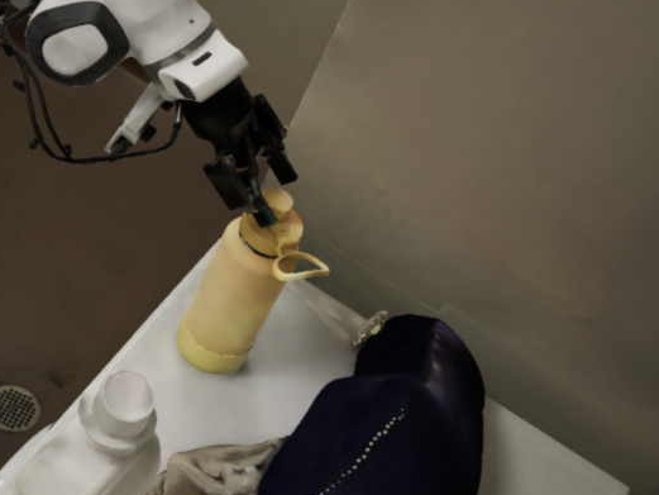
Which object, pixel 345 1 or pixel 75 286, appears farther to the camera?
pixel 345 1

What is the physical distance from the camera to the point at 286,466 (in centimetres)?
127.7

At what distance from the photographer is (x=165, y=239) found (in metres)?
3.148

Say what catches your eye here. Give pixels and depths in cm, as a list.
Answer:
- white laundry detergent jug [70, 475]: 97.5 cm
- yellow water bottle [223, 294]: 132.5 cm

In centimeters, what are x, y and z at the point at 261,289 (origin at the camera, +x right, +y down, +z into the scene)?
(-7.8, 4.8, 130.9)

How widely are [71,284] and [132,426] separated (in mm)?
2013

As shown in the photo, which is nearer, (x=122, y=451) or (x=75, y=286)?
(x=122, y=451)

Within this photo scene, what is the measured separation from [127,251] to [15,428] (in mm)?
653

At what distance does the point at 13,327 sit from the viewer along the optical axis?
275.9cm

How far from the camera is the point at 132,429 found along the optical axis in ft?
3.184

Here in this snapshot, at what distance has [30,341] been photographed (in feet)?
9.025

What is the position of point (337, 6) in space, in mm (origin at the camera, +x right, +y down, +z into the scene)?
(21, -664, 3173)

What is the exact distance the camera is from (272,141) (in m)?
1.268

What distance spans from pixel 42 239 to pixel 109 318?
290mm

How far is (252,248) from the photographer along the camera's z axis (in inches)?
50.76

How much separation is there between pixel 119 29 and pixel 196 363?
17.68 inches

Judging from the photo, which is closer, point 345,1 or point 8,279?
point 8,279

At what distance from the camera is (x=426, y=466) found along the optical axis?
4.092 ft
